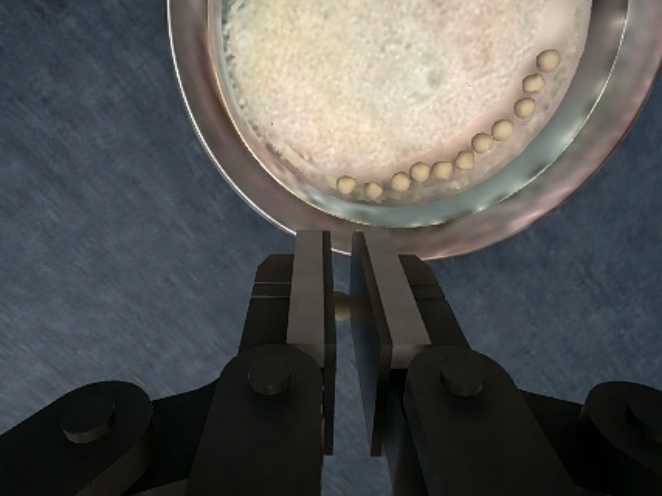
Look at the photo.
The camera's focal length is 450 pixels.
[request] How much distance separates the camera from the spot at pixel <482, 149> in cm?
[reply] ~14.7 cm
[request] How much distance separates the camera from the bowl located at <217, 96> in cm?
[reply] ~13.1 cm
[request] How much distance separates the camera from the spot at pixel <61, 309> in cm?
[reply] ~19.7 cm
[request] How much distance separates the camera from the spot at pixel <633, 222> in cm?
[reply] ~19.5 cm
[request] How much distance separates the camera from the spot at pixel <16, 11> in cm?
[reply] ~15.1 cm
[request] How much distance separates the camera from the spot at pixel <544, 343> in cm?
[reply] ~21.7 cm
